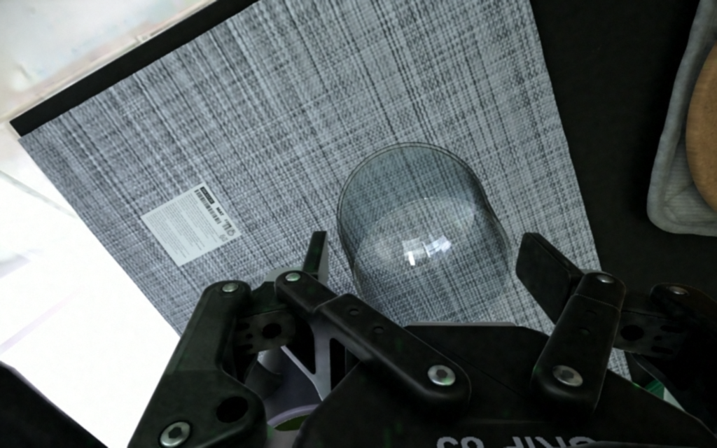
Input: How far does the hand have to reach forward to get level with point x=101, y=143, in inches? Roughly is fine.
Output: Still 3 inches.
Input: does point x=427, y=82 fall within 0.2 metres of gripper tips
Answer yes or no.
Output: Yes.
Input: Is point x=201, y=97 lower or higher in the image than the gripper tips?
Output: Point x=201, y=97 is higher in the image.
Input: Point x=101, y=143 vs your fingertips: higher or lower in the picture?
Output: In the picture, point x=101, y=143 appears higher than the fingertips.
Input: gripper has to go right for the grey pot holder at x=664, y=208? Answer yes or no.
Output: Yes.
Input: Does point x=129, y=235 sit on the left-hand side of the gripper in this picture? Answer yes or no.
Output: Yes.
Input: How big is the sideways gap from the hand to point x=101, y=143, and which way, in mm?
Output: My estimate is 201 millimetres left.
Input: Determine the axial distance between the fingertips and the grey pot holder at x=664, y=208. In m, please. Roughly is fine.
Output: I'd say 0.08 metres.
